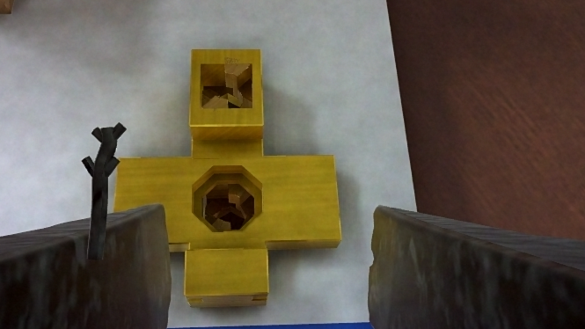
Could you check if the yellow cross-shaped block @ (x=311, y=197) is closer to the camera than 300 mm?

yes

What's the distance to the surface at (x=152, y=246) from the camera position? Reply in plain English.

Approximately 68 mm.

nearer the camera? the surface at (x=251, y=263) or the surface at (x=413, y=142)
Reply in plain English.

the surface at (x=251, y=263)

